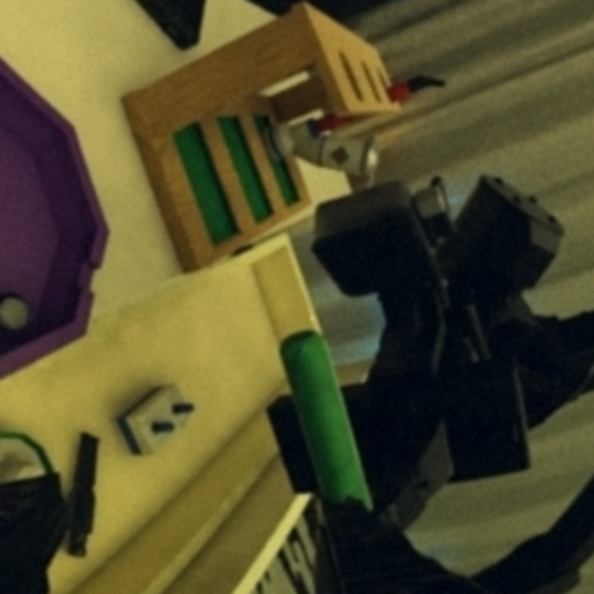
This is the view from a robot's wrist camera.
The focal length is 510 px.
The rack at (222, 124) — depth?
The rack at (222, 124) sits about 42.6 cm away.

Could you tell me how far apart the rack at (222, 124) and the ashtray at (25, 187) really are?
23.9 cm

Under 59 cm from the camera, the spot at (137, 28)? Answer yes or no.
yes

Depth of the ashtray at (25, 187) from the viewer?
It's roughly 22.0 cm from the lens.

